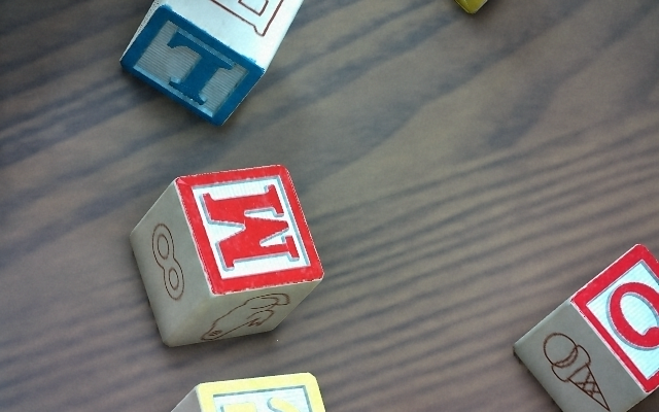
Tell me the distance between the camera and the block at [227, 252].
Answer:
555mm
Checking: how far is point [404, 334] from my camera right now?
Answer:
603mm
Along the viewing direction, how far away is point [153, 260]?
Answer:
571mm
For this image, determine the depth of point [487, 195].
Answer:
634mm
depth from camera for point [455, 245]
Answer:
622mm
